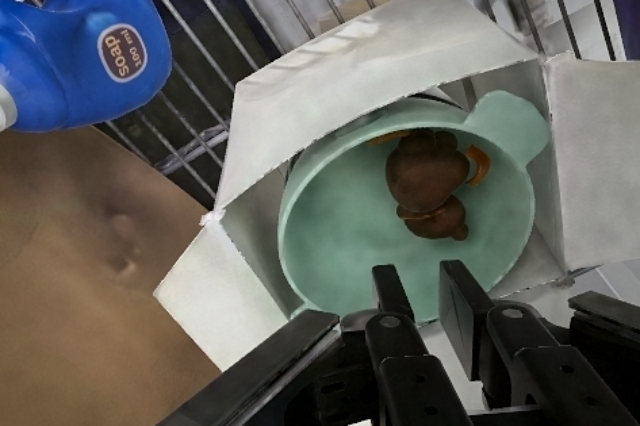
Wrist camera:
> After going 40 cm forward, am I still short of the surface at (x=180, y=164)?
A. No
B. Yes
A
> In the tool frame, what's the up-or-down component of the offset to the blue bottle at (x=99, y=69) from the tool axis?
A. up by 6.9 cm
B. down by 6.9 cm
A
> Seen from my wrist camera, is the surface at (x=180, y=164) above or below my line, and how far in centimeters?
up by 0.5 cm
